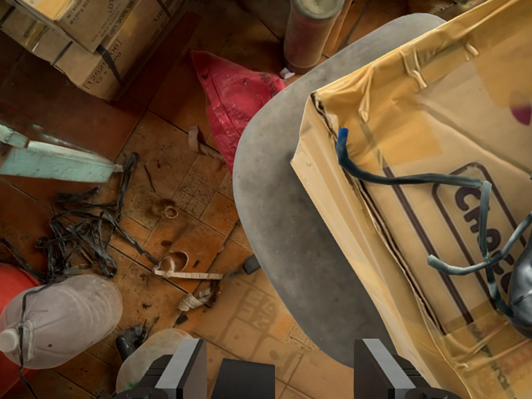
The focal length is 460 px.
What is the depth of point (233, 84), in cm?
103.8
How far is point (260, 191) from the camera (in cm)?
58.3
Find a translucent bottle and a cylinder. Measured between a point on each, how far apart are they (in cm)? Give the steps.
Translucent bottle: pixel (43, 322), depth ≈ 91.1 cm
Cylinder: pixel (312, 20), depth ≈ 87.3 cm
Difference in the image plane ≈ 79.1 cm
Depth difference = 91.1 − 87.3 = 3.8 cm
Total distance = √(difference in the image plane² + depth difference²) = √(79.1² + 3.8²) = 79.2 cm
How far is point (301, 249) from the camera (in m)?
0.582
